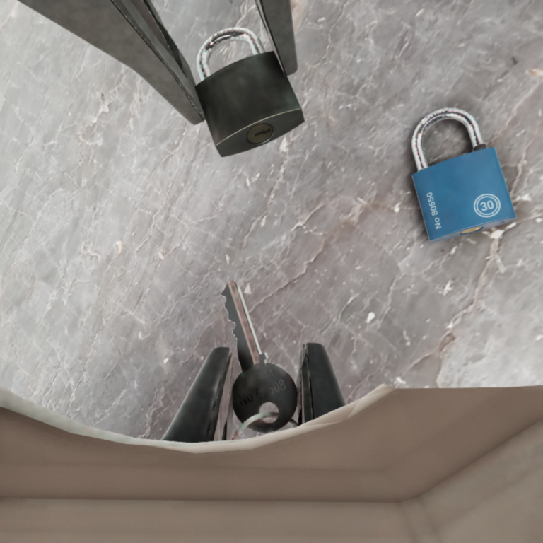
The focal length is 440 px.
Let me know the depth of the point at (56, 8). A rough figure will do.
About 0.10 m.
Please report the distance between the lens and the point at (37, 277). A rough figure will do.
About 0.36 m.
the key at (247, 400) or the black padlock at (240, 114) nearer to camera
The key.
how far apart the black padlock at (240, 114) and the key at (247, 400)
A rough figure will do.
About 0.09 m.
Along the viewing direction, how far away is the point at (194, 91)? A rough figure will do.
About 0.16 m.
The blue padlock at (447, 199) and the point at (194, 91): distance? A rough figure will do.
About 0.12 m.
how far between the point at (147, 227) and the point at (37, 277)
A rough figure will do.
About 0.12 m.
